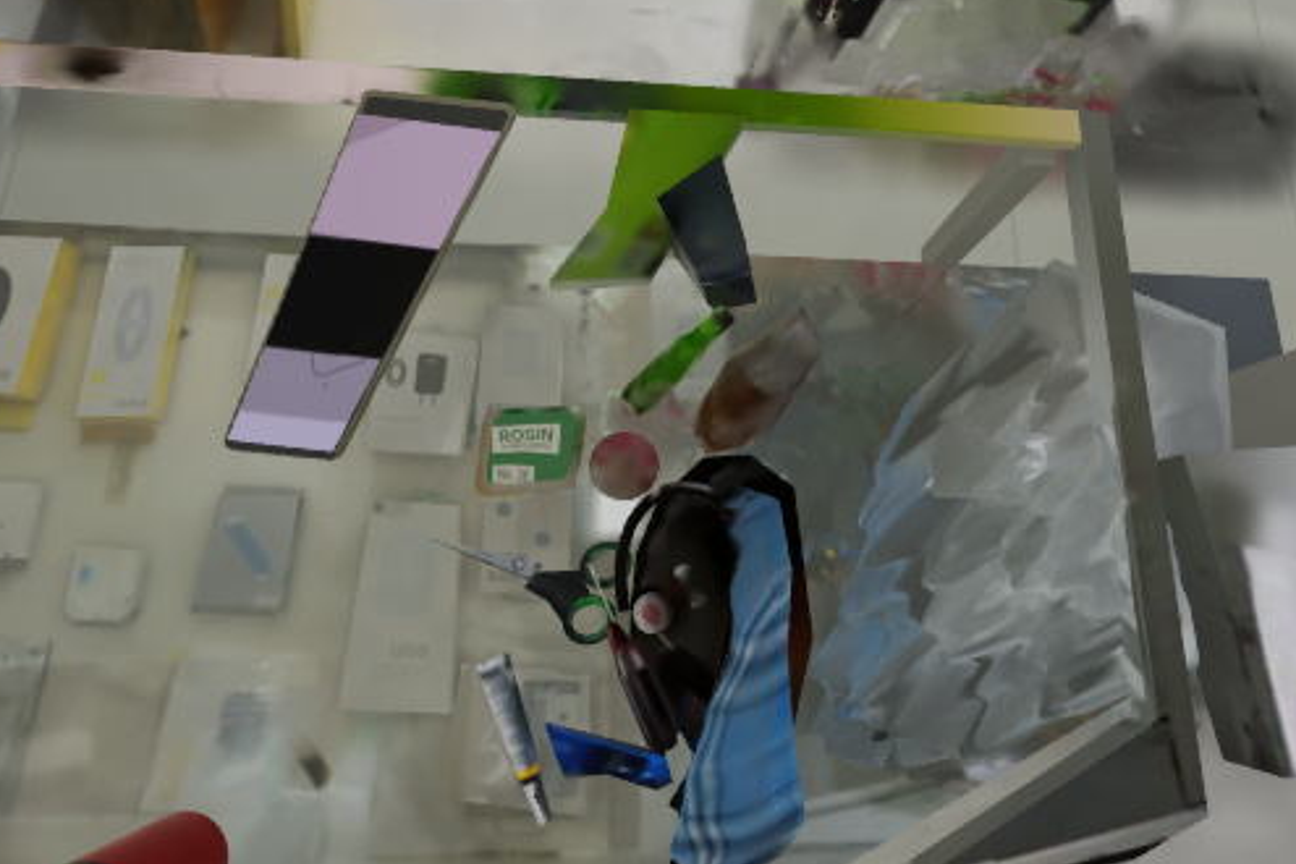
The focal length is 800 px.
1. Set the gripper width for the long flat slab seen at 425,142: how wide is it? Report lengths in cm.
9.2
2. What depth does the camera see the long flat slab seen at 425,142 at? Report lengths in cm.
58.8
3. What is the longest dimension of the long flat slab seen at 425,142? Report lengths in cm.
28.4
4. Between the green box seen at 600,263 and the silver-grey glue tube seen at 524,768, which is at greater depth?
green box
